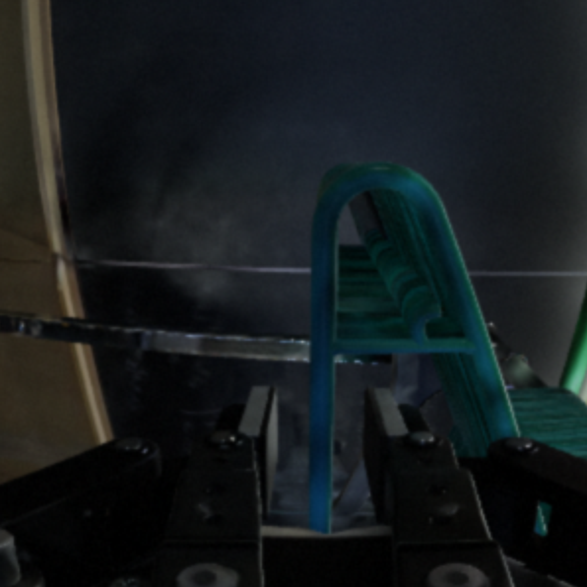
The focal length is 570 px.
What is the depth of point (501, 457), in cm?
9.7
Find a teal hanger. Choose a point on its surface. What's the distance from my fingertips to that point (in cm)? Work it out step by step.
Where the fingertips would meet: pixel (318, 420), depth ≈ 15.1 cm
Teal hanger: pixel (457, 278), depth ≈ 19.0 cm
Ahead = object depth − fingertip depth = 19.0 − 15.1 = 3.9 cm
Right of the fingertips ≈ 4.8 cm
Down from the fingertips ≈ -3.5 cm
Total distance = √(ahead² + right² + down²) = √(3.9² + 4.8² + (-3.5)²) = 7.1 cm
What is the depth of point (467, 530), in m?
0.064
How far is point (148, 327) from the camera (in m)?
0.633
